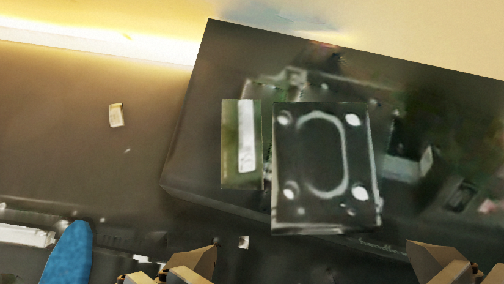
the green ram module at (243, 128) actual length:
2.5 inches.
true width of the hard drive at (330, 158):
2.7 inches.
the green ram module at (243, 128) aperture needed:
1.1 inches.
